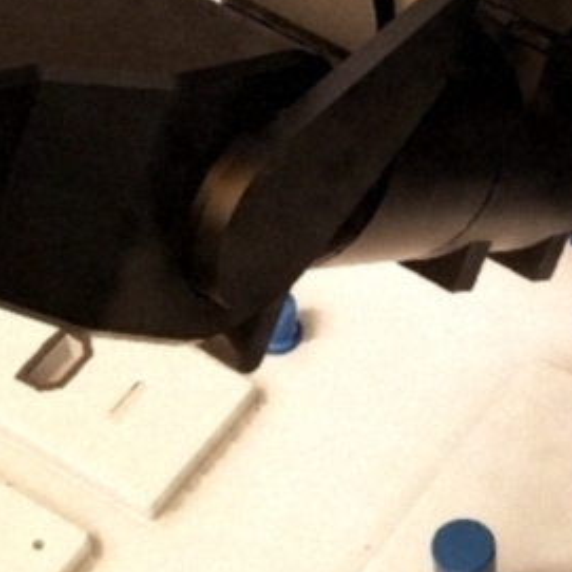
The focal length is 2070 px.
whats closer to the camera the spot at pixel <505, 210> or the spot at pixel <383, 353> The spot at pixel <505, 210>
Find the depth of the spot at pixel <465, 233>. 0.447 meters
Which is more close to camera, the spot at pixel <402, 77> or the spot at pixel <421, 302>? The spot at pixel <402, 77>
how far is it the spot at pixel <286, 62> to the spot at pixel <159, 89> 0.031 meters
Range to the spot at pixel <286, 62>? 0.347 meters
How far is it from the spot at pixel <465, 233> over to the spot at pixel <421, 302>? 0.177 meters
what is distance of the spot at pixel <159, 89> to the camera 0.324 meters
